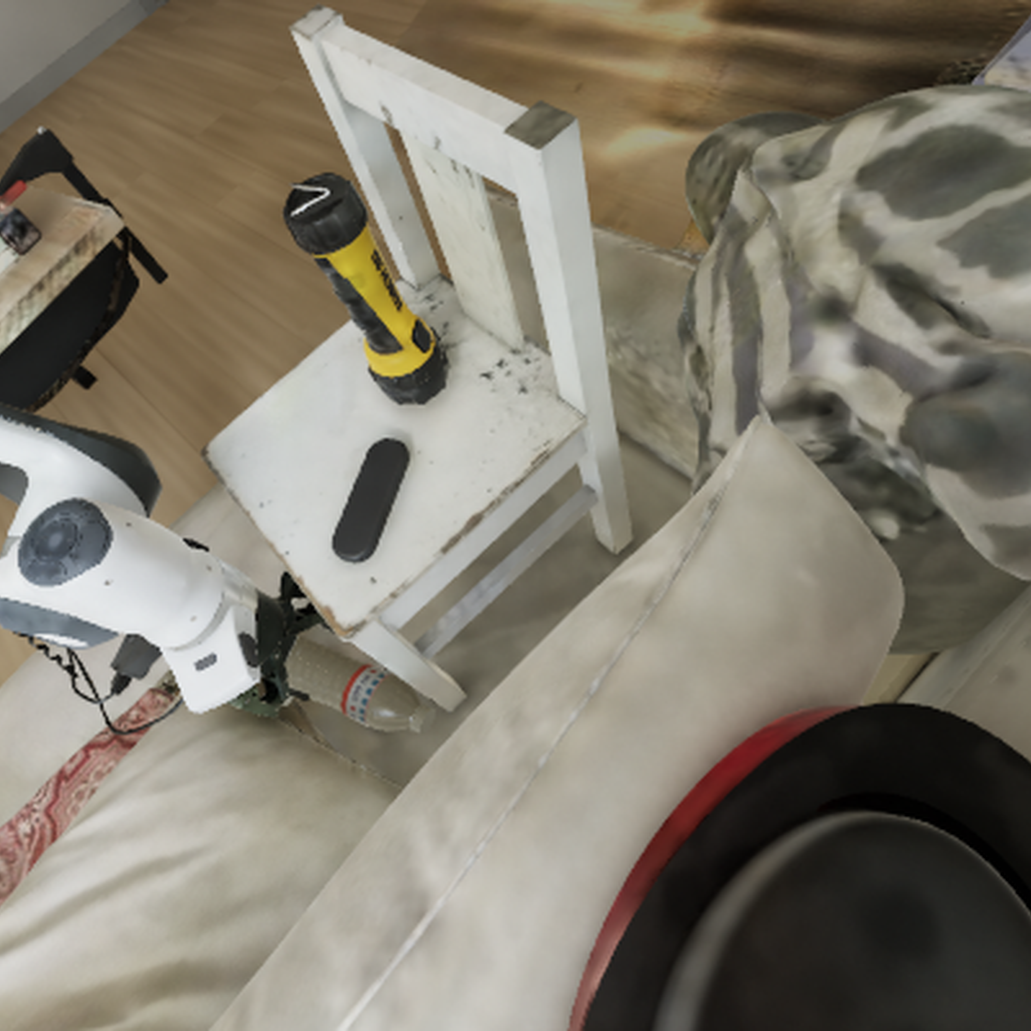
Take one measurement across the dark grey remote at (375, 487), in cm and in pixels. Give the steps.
Real size ≈ 11.5 cm
Opposite edges: (346, 561), (396, 438)
Size in pixels = √((396 - 346)² + (561 - 438)²) = 133 px
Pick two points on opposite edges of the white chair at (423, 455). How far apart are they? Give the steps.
Real size ≈ 42.1 cm
Opposite edges: (381, 662), (499, 95)
Size in pixels = √((499 - 381)² + (662 - 95)²) = 579 px
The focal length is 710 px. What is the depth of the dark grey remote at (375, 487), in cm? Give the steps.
Distance = focal length · real size / size in pixels = 710 · 11.5 / 133 = 61.4 cm
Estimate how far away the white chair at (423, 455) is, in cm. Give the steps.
Distance = focal length · real size / size in pixels = 710 · 42.1 / 579 = 51.6 cm
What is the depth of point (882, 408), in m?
0.426
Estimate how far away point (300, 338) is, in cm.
179.2
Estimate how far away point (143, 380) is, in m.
1.916
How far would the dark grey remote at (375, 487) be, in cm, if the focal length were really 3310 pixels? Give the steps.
Distance = focal length · real size / size in pixels = 3310 · 11.5 / 133 = 286.2 cm
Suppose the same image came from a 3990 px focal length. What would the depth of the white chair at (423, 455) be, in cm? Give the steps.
Distance = focal length · real size / size in pixels = 3990 · 42.1 / 579 = 290.1 cm
